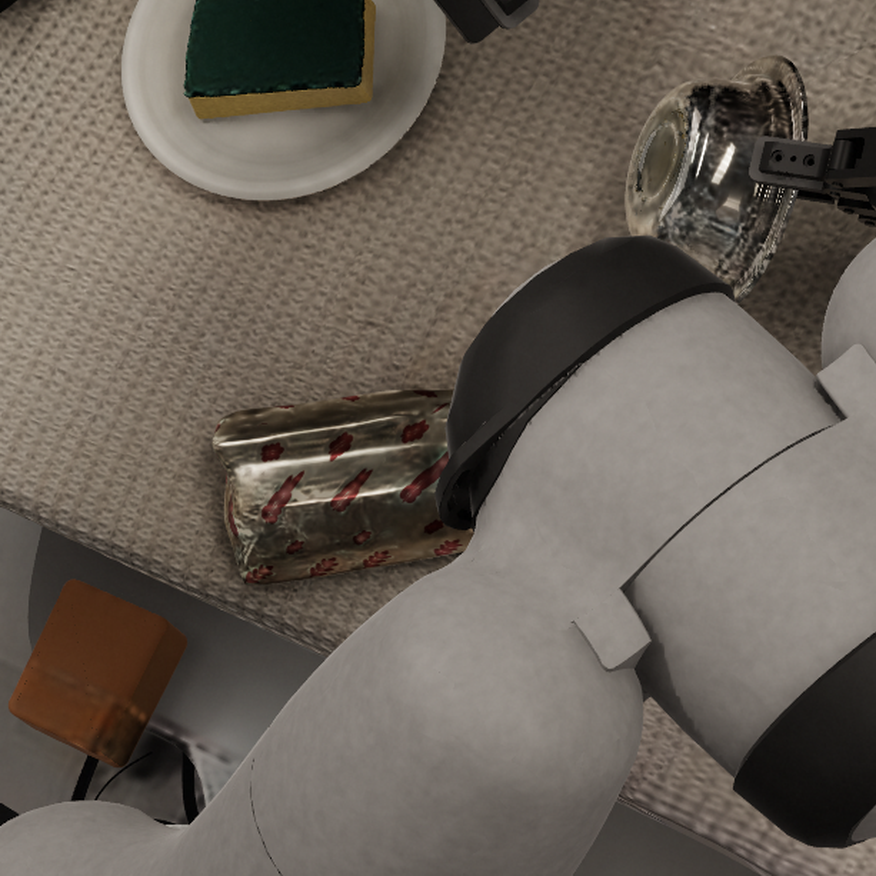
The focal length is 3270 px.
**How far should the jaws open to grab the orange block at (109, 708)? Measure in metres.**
0.10

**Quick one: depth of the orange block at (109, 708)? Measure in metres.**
2.34

